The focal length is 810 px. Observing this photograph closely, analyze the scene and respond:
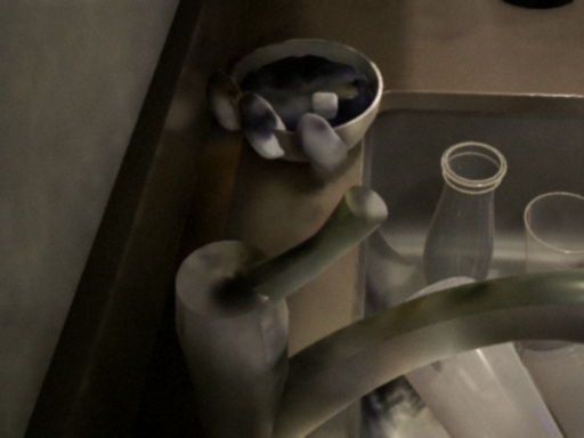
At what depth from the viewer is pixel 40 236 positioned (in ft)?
1.308

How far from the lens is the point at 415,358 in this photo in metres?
0.359

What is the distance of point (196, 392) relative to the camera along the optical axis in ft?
1.305

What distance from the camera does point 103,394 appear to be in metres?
0.442

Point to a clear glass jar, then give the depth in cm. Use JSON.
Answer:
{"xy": [462, 194], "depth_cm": 70.7}

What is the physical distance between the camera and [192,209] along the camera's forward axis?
0.634 meters

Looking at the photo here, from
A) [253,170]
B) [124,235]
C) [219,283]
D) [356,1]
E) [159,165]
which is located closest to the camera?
[219,283]

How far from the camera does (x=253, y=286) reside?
34.6cm

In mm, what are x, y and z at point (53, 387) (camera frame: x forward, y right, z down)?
(406, -119, 84)

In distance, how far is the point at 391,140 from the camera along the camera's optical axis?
778 mm

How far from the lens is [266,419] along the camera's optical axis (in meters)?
0.402

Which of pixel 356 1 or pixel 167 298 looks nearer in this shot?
pixel 167 298

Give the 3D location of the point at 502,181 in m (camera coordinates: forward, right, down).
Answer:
(0.803, 0.208, -0.037)

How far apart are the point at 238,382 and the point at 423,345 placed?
0.279 feet

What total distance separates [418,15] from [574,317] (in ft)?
1.766

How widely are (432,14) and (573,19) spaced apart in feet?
0.446

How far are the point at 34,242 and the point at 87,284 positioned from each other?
6.4 cm

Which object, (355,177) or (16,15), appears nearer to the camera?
(16,15)
